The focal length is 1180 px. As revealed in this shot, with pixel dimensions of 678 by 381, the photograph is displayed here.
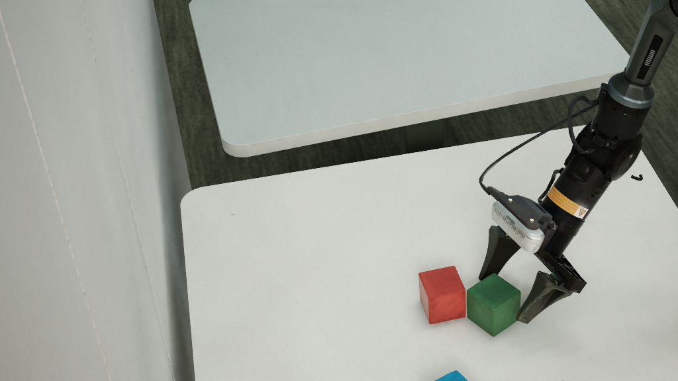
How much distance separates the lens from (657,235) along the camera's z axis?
5.332 ft

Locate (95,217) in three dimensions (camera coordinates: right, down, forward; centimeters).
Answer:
(-21.0, 2.3, 101.6)

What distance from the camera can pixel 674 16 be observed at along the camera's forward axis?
4.149 feet

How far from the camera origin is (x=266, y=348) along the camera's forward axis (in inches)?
59.77

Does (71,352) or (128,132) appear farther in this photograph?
(128,132)

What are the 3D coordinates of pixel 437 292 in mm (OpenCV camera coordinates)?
(126, 130, 1501)

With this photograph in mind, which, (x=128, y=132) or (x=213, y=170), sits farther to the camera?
(x=213, y=170)

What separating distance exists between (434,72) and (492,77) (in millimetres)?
99

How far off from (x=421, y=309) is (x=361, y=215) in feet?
0.704

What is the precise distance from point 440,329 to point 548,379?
158 mm

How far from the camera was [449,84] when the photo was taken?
6.427ft

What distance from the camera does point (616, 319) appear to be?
1.507 m

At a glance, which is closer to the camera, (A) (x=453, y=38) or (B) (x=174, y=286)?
(B) (x=174, y=286)

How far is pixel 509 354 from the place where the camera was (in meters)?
1.475

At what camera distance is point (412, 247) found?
164.7 centimetres

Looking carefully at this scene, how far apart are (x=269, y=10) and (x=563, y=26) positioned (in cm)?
54.1

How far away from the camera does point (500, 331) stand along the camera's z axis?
1502mm
